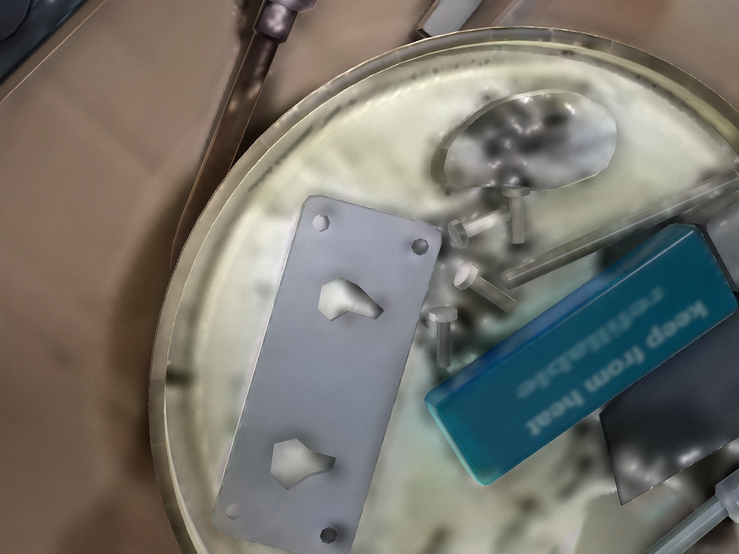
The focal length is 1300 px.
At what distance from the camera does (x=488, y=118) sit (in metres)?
0.260

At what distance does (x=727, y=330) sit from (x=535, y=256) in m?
0.047

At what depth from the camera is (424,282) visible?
0.873 ft

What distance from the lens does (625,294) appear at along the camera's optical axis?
0.264m

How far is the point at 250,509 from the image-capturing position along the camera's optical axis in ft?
0.872

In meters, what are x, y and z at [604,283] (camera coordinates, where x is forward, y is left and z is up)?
(0.266, -0.048, -0.001)

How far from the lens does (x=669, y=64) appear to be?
0.857ft

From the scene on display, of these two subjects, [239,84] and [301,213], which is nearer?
[301,213]

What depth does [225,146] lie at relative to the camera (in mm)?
282

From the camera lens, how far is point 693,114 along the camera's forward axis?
0.897 feet

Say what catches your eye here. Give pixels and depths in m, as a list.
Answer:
- small screw (469, 273): 0.264 m
- grey metal plate (302, 351): 0.263 m
- teal lighter (498, 384): 0.263 m

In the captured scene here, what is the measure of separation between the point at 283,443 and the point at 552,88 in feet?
0.302

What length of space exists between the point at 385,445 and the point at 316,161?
0.061 metres

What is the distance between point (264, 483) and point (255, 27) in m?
0.097

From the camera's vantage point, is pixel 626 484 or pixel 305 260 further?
pixel 626 484

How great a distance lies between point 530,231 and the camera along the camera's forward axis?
271mm

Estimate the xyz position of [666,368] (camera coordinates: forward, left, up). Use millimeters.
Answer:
(280, -64, -20)
